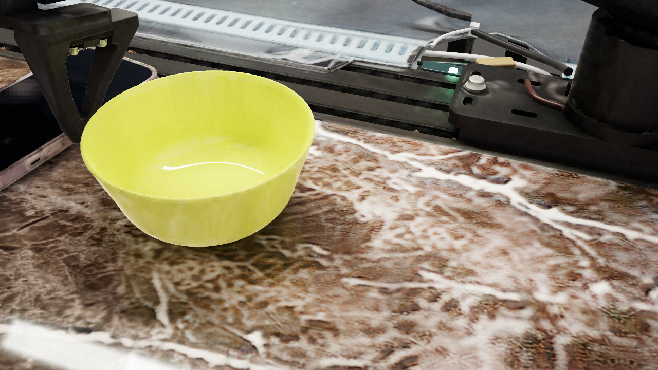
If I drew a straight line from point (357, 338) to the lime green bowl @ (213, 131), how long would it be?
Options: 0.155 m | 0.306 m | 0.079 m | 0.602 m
0.155 m
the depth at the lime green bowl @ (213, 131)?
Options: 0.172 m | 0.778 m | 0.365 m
0.365 m
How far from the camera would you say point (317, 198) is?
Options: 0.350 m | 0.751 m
0.350 m
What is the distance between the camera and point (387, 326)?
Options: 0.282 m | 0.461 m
0.282 m
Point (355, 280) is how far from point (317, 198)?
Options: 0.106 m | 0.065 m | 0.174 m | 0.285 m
0.065 m
